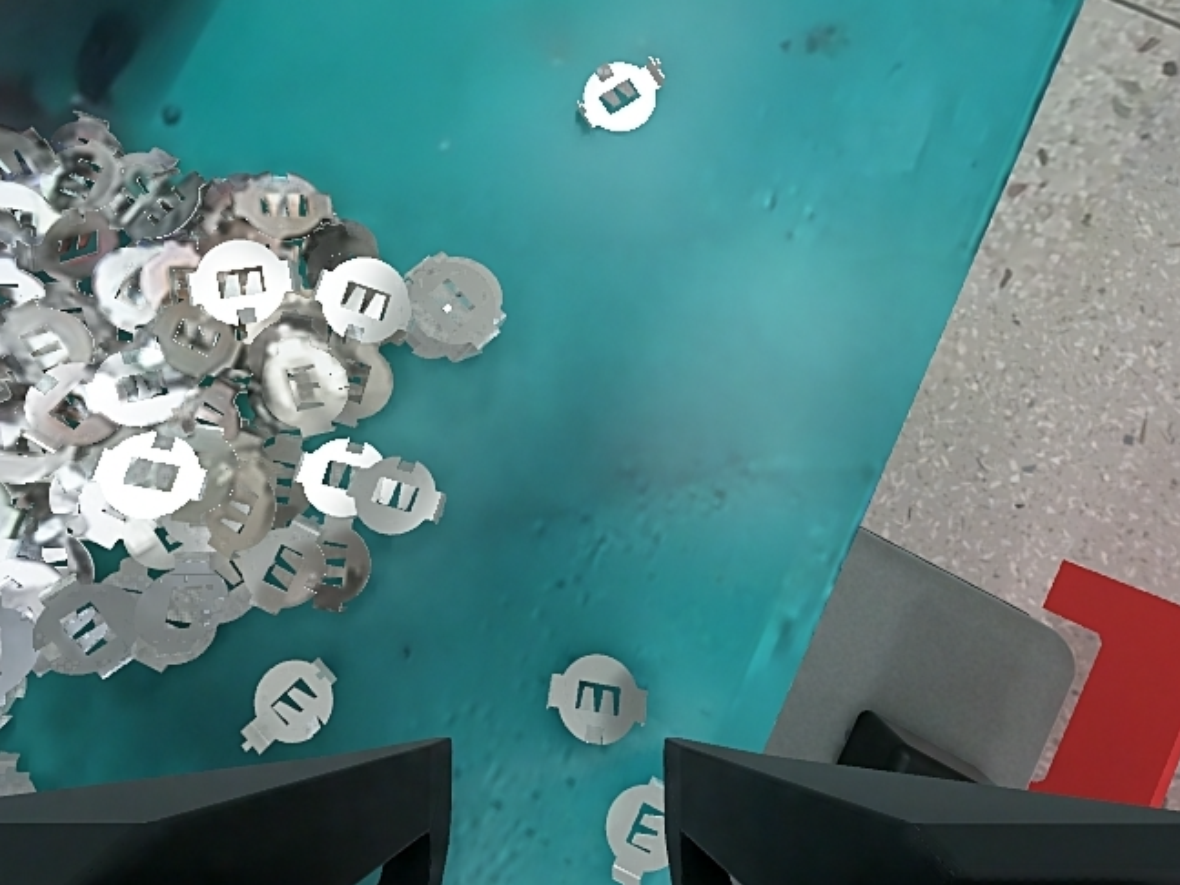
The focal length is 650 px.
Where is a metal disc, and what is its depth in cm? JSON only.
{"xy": [596, 667], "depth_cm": 14.6}
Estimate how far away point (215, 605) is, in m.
0.14
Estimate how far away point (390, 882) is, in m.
0.08
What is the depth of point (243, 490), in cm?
14.3
